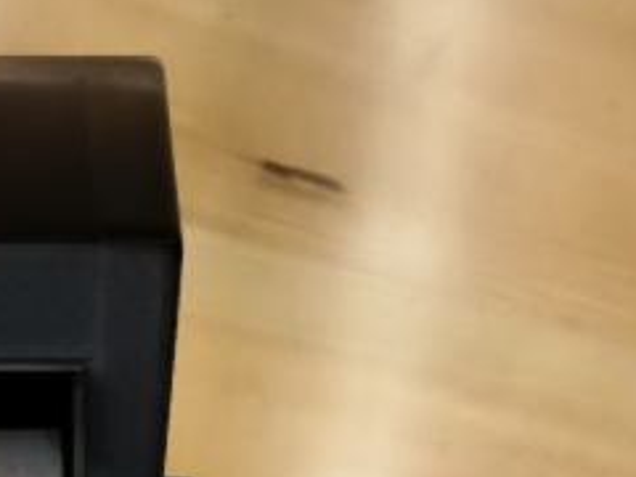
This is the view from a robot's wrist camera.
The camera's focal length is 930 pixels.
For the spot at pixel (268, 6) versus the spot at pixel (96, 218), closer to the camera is the spot at pixel (96, 218).
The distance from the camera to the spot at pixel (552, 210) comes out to 30 centimetres.
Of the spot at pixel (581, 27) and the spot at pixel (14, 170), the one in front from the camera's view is the spot at pixel (14, 170).
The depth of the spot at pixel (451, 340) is 30 centimetres.
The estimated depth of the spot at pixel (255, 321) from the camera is 28 centimetres.
